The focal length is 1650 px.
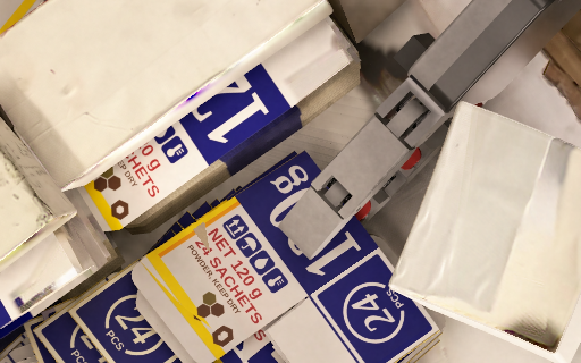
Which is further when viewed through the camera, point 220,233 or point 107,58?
point 220,233

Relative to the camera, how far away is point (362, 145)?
1.18m

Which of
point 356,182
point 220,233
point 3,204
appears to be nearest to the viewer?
point 3,204

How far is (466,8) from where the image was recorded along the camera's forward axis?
1.12 m

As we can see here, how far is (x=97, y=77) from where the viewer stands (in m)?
1.15

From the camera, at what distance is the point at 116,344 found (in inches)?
48.61

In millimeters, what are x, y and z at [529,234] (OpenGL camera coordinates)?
(149, -33, -1029)

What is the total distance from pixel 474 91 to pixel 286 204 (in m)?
0.19

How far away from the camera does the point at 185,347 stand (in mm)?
1227

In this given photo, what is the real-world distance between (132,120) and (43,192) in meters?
0.08

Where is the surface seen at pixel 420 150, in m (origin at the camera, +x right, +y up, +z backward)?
(0.099, 0.024, -1.261)

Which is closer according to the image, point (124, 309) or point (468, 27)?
point (468, 27)

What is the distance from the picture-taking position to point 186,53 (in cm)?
113.7

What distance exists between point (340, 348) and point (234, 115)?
19.7 cm

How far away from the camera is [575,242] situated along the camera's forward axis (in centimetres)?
102.2

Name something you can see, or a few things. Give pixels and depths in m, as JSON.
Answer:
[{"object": "flat carton", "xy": [178, 315], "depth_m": 1.234}]

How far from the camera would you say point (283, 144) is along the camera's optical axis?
133.3cm

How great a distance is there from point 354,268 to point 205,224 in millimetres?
118
